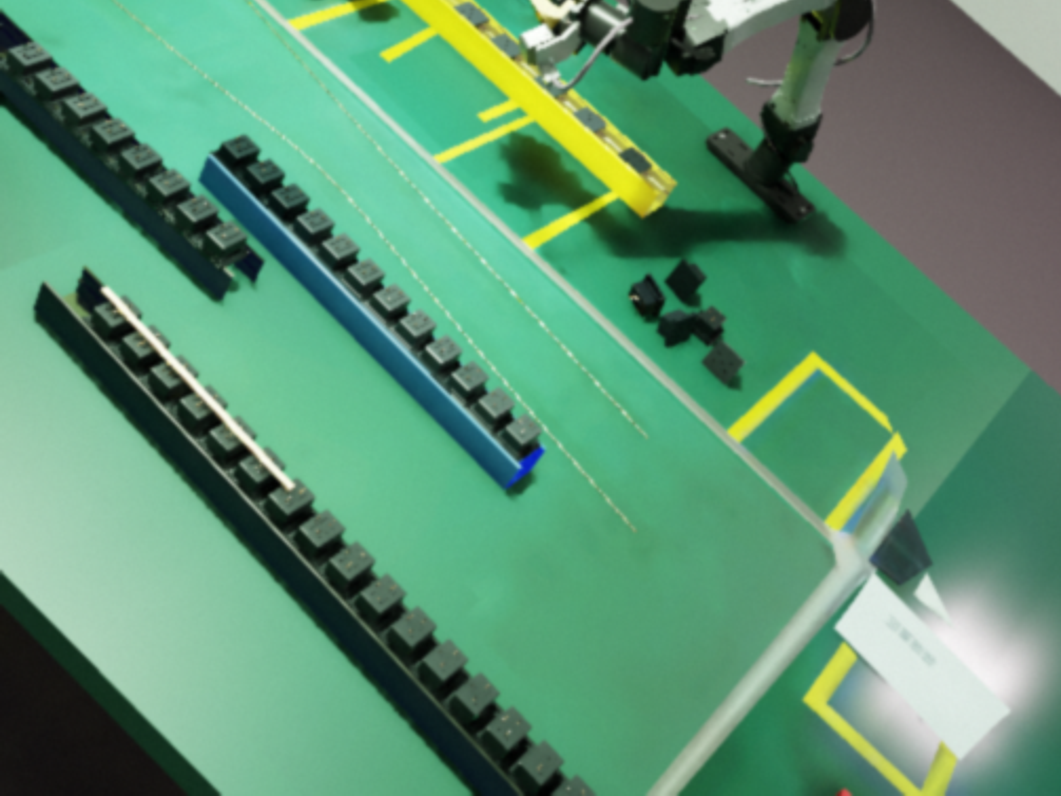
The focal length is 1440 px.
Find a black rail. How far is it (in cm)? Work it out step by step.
Position in the image: (201, 243)
Endpoints: (94, 181), (134, 137)
Span in the image = √((134 - 94)² + (181 - 137)²) = 59 px
Real span ≈ 6.6 cm
Depth = focal length × real span / span in the image = 1440 × 6.6 / 59 = 161.1 cm
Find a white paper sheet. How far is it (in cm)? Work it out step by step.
Position in the image: (962, 725)
Endpoints: (852, 601), (984, 734)
Span in the image = √((984 - 852)² + (734 - 601)²) = 187 px
Real span ≈ 21.7 cm
Depth = focal length × real span / span in the image = 1440 × 21.7 / 187 = 167.1 cm
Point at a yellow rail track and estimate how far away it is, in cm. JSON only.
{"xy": [648, 191], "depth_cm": 204.6}
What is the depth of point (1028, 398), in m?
2.26
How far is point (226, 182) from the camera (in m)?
1.66
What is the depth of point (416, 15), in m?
2.13
